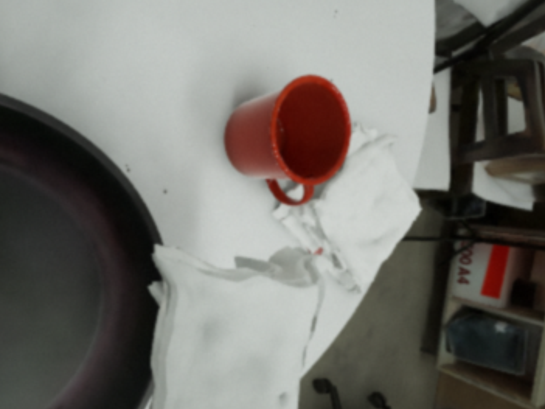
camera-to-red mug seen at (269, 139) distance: 11.8 in
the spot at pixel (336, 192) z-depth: 16.7 in
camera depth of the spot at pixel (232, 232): 14.6 in
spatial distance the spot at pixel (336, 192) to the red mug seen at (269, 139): 5.8 in
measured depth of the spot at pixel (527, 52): 66.1 in
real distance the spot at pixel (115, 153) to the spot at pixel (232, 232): 5.8 in
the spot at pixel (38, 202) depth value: 9.3 in
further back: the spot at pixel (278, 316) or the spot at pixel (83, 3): the spot at pixel (83, 3)
